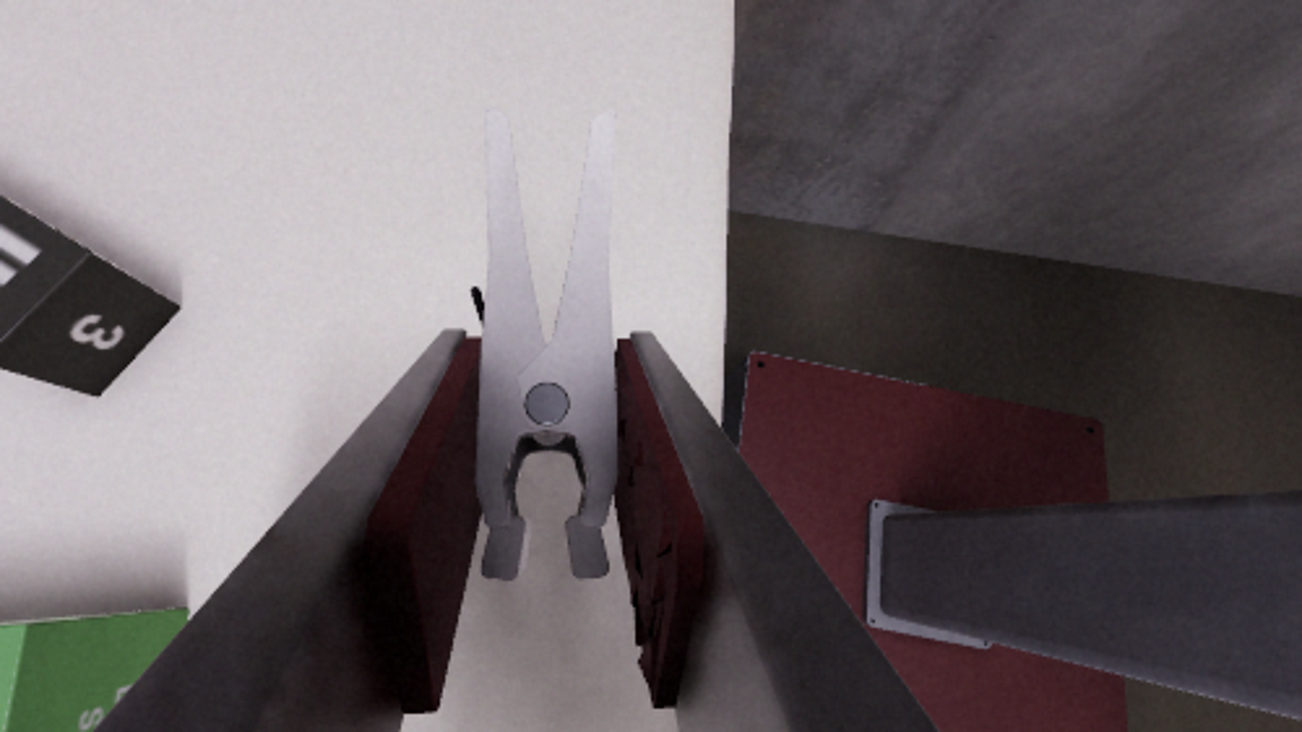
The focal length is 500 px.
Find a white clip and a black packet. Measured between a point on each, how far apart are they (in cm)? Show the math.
White clip: pixel (555, 386), depth ≈ 6.7 cm
Black packet: pixel (16, 308), depth ≈ 14.3 cm
Gap across the image ≈ 16.0 cm
Depth gap = 14.3 − 6.7 = 7.6 cm
Straight-line distance = √(gap across the image² + depth gap²) = √(16.0² + 7.6²) = 17.7 cm
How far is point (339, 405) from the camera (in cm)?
17.8
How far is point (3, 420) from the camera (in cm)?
17.0
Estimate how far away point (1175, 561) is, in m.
0.379
